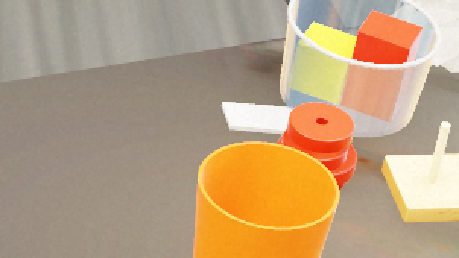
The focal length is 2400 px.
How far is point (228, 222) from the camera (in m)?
1.26
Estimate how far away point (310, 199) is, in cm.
132.1
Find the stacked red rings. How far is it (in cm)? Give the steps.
Pixel: (321, 129)
Edge pixels: (288, 121), (352, 134)
Apparent span = sqrt((352 - 288)**2 + (134 - 121)**2) = 65 px
True span ~ 3.8 cm
Depth = focal length * true span / apparent span = 2400 * 3.8 / 65 = 140.3 cm
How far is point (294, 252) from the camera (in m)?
1.27
